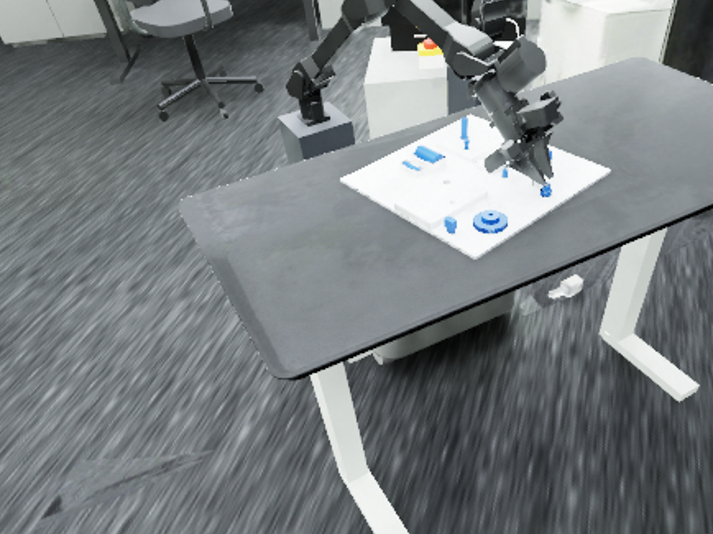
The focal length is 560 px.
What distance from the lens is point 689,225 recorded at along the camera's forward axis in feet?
7.061

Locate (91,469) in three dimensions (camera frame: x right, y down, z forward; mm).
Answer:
(-765, 612, 1617)

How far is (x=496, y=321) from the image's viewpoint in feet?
6.151

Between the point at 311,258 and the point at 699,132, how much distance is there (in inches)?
34.39

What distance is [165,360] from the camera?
194.3cm

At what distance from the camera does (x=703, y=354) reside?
5.351ft

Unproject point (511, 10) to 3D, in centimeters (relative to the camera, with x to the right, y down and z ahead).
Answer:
(60.7, -91.6, 228.1)

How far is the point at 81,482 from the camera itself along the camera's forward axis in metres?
1.584

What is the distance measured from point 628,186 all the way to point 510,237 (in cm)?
28.1

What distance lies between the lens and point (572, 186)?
108.5 centimetres

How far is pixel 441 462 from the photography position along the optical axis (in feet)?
4.784

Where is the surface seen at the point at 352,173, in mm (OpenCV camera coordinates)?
(2, -172, 1227)

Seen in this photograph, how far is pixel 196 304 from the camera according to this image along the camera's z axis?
7.099 feet

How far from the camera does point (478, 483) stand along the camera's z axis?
1387 mm
